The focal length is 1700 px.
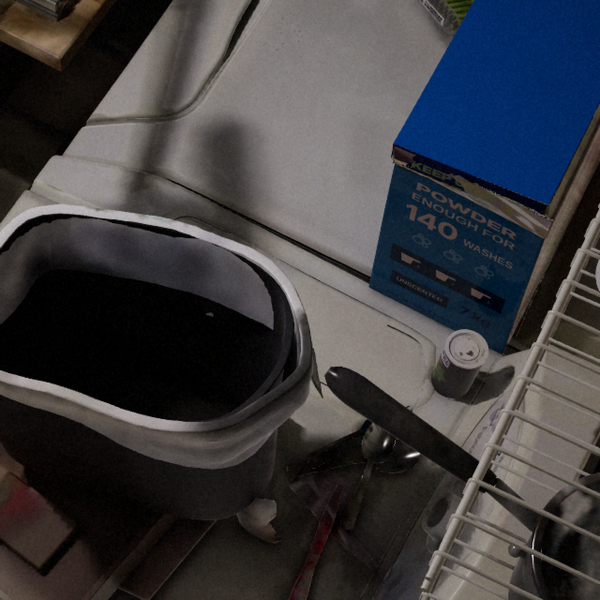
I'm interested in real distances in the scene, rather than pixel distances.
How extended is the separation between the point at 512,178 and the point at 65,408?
18.07 inches

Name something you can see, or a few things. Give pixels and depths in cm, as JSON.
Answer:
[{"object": "small cylindrical container", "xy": [451, 378], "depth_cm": 171.5}, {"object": "black bin", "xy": [135, 372], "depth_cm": 167.4}]

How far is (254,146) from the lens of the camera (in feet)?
6.194

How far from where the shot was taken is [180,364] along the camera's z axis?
5.394 ft

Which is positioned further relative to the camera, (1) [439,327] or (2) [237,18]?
(2) [237,18]

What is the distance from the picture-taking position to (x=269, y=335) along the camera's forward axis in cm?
151.4

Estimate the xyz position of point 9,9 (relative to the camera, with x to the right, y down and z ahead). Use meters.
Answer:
(-0.359, -0.359, 2.105)

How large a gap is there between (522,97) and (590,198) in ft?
0.970

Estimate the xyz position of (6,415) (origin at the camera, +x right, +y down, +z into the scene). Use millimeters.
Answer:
(-259, 102, 1499)

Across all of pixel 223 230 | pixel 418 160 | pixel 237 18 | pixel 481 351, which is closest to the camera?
pixel 418 160

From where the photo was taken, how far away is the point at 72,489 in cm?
167.1

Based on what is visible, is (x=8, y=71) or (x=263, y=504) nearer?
(x=263, y=504)

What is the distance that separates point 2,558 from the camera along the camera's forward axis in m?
1.635

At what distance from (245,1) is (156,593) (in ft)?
2.412

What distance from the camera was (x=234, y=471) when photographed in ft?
4.939

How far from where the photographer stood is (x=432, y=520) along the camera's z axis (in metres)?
1.583

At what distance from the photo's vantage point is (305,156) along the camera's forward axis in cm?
188.7
